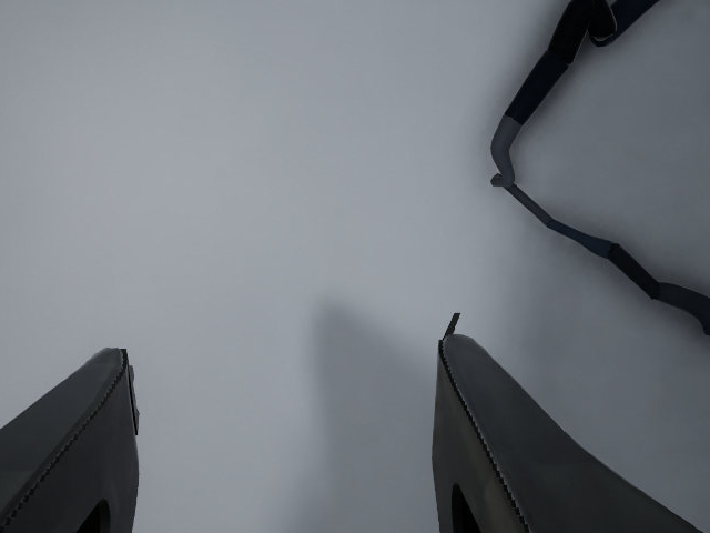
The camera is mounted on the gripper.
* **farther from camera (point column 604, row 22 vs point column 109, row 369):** Point column 604, row 22.
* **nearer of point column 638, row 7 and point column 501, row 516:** Point column 501, row 516.
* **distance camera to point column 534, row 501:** 7 centimeters.
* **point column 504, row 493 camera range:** 8 centimeters.
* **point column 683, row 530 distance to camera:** 7 centimeters.
